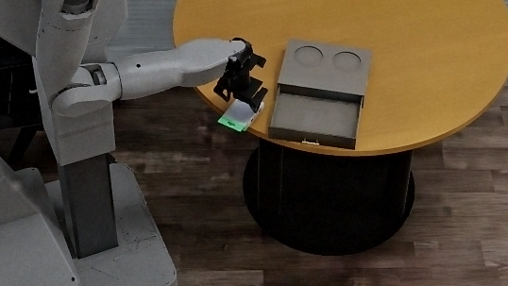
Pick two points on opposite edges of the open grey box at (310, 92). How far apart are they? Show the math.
Actual size ≈ 24.1 cm
Edge pixels: (277, 87), (364, 101)
Size in the image = √((364 − 277)² + (101 − 87)²) = 88 px
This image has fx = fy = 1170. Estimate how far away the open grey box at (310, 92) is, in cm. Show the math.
Depth = focal length × actual size ÷ size in the image = 1170 × 24.1 ÷ 88 = 320.4 cm
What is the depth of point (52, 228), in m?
3.246
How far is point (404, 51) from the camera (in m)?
3.391
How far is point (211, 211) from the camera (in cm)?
385.4
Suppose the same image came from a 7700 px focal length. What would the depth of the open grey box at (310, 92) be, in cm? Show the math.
Depth = focal length × actual size ÷ size in the image = 7700 × 24.1 ÷ 88 = 2108.8 cm
